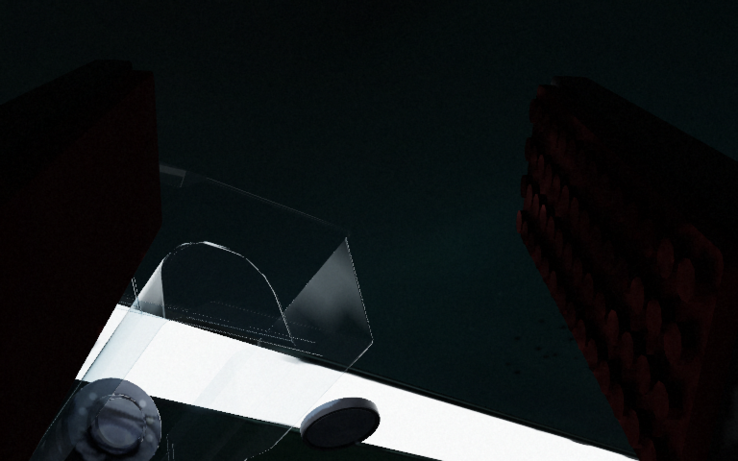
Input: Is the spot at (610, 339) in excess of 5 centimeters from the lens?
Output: yes
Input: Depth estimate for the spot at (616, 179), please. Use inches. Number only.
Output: 2.9
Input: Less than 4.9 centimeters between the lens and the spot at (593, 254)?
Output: no
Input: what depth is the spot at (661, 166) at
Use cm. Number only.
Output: 7.0
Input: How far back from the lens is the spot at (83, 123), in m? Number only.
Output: 0.078
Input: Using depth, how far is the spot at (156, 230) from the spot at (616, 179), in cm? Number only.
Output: 6.1
